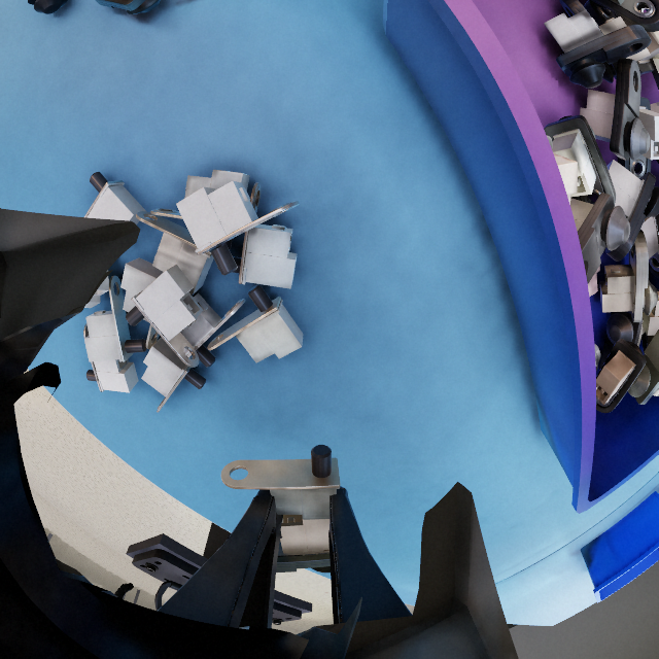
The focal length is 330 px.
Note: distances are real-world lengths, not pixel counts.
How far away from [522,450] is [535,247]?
154 mm

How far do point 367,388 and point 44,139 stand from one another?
0.21 meters

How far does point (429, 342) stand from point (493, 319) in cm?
3.3

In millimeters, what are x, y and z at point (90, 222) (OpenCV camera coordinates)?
(-12, -6, 13)

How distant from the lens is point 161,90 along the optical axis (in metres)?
0.10

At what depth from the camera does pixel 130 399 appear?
0.16m

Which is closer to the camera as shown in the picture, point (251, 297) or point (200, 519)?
point (251, 297)

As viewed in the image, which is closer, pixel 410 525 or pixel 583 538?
pixel 410 525

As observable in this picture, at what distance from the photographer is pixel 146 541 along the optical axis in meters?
0.24

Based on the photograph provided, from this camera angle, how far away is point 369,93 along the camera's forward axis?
0.10m

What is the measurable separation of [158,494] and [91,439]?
46.0 centimetres

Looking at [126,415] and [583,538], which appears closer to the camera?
[126,415]

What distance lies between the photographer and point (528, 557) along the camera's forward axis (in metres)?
0.27

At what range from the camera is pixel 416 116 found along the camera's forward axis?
0.10m

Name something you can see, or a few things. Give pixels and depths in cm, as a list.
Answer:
- blue bin (608, 558): 23.9 cm

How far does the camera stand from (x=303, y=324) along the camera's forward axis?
0.14 metres

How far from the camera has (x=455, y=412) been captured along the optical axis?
16.2cm

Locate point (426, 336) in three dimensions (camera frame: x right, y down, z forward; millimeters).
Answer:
(44, 3, 143)
